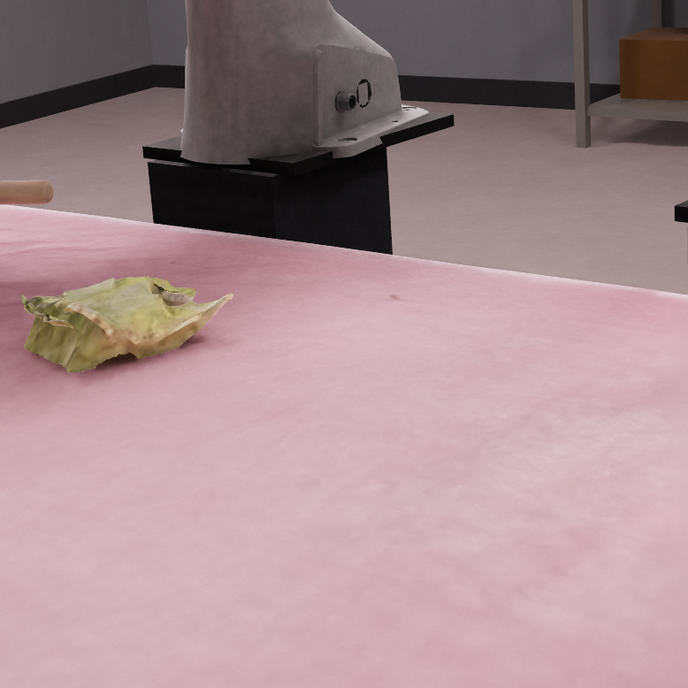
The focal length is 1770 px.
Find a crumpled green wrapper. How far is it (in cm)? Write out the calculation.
Pixel: (149, 315)
Endpoints: (27, 338), (231, 298)
Apparent size = sqrt((231 - 27)^2 + (338 - 298)^2) = 208 px
Physical size ≈ 11.7 cm
Distance from the camera = focal length * physical size / apparent size = 1770 * 11.7 / 208 = 99.6 cm
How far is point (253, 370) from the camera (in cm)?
91.5
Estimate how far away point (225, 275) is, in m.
1.098
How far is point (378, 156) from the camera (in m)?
1.457
